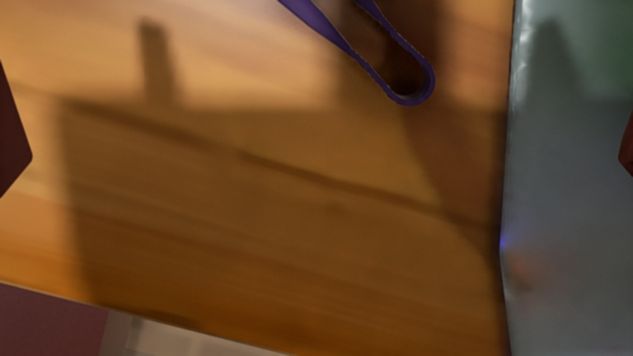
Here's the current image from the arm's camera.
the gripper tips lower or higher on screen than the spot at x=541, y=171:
Higher
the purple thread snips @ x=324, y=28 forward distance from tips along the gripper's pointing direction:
0.056 meters
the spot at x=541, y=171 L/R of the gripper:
Right
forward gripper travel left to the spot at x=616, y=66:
0.060 meters
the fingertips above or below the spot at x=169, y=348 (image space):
Above
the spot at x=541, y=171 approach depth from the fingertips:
0.054 meters
